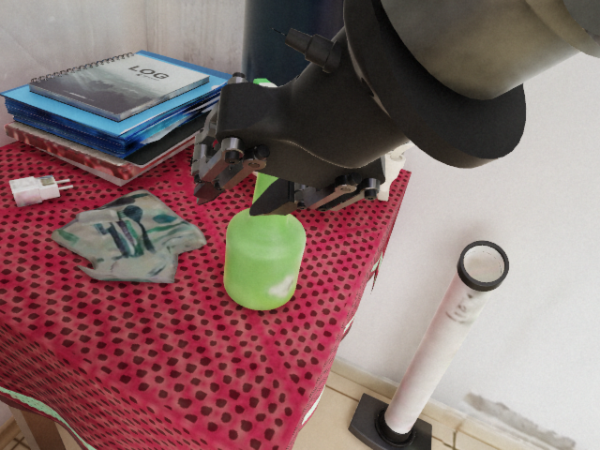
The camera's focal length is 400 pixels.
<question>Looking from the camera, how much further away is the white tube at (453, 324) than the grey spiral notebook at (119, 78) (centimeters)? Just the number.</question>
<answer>16.4</answer>
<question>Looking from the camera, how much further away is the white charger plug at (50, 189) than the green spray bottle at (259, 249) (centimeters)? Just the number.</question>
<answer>12.9</answer>
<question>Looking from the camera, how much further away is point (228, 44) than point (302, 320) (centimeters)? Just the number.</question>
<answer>39.9</answer>
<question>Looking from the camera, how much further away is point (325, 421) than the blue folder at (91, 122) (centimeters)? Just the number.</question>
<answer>57.6</answer>
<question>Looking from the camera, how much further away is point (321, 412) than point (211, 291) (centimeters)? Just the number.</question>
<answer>69.3</answer>
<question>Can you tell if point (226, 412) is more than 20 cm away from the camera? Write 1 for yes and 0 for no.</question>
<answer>1</answer>
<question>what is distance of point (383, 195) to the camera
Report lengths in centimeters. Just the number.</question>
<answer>64.4</answer>
